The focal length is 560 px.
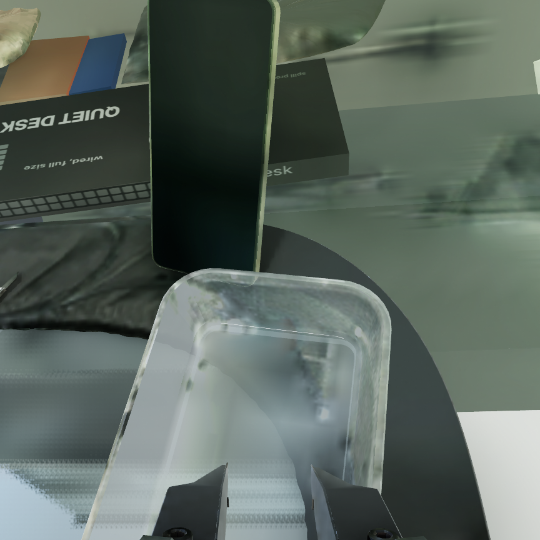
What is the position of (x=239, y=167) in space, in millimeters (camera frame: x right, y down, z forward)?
(-17, -57, 315)

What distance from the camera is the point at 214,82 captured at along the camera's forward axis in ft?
0.985

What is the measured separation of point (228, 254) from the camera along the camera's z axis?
340mm

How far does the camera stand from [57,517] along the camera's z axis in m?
0.282

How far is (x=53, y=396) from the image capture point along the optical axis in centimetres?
32.3

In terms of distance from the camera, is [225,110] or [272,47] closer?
[272,47]

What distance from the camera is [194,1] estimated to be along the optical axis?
0.287m

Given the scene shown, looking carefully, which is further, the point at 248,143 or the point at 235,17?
the point at 248,143

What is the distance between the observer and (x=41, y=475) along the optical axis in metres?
0.295

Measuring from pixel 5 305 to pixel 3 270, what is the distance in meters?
0.031

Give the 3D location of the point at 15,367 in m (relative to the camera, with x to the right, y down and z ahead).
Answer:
(-0.155, 0.059, 0.337)

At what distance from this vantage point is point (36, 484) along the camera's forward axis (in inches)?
11.52

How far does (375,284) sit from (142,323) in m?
0.144

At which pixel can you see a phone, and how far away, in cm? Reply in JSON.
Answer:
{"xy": [217, 224], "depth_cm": 33.5}

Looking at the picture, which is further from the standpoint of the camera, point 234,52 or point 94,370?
point 94,370

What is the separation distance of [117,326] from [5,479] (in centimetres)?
10.3

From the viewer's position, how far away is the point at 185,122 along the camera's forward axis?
0.315 metres

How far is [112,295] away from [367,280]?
0.161 metres
